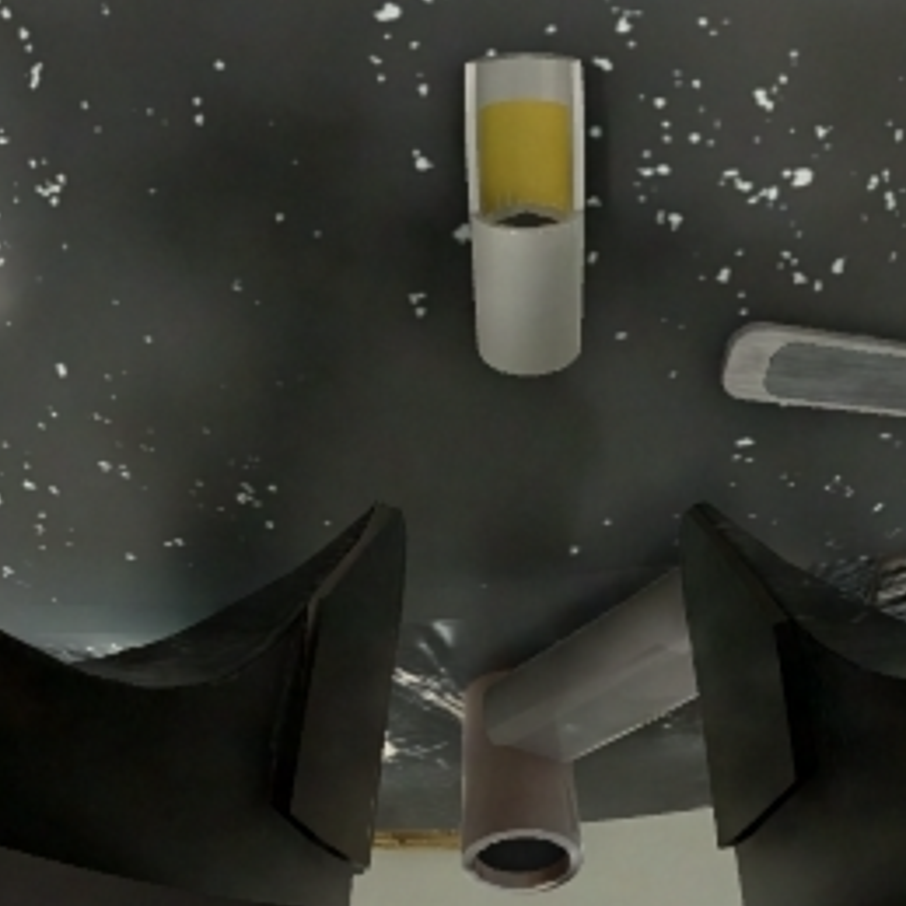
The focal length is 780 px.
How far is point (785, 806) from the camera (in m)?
0.087
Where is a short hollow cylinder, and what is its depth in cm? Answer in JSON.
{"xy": [540, 316], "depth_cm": 14.3}
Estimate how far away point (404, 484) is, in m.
0.199
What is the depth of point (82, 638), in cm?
25.1
